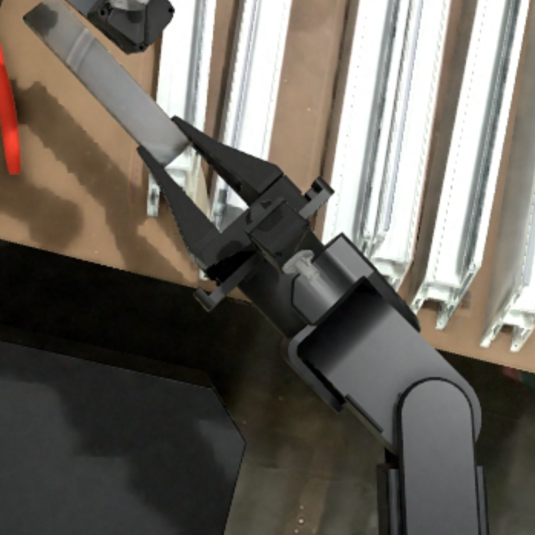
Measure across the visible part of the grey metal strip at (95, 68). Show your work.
Physical size ≈ 12.1 cm
Edge pixels: (37, 4), (177, 157)
Size in the image = √((177 − 37)² + (157 − 4)²) = 207 px
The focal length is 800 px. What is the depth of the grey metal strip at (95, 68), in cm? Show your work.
Distance = focal length × physical size ÷ size in the image = 800 × 12.1 ÷ 207 = 46.8 cm
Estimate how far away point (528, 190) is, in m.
0.61
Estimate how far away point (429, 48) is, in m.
0.60
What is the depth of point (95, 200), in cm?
58.7
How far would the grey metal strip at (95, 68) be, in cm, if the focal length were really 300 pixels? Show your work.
Distance = focal length × physical size ÷ size in the image = 300 × 12.1 ÷ 207 = 17.5 cm
